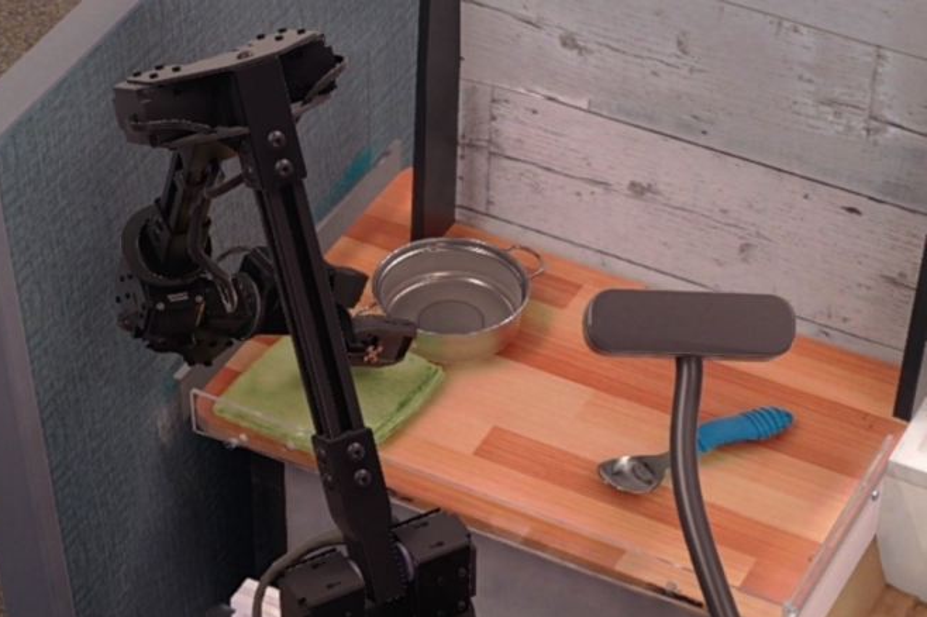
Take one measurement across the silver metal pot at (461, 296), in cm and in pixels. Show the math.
True size ≈ 9.8 cm
Endpoints: (381, 262), (519, 322)
Size in the image = sqrt((519 - 381)^2 + (322 - 262)^2) = 150 px
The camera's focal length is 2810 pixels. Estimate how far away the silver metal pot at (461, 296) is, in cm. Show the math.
Depth = focal length * true size / size in the image = 2810 * 9.8 / 150 = 183.6 cm
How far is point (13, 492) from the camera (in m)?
1.64
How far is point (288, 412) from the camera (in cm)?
169.2
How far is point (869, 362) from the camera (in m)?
1.74
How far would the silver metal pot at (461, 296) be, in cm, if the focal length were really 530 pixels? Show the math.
Depth = focal length * true size / size in the image = 530 * 9.8 / 150 = 34.6 cm
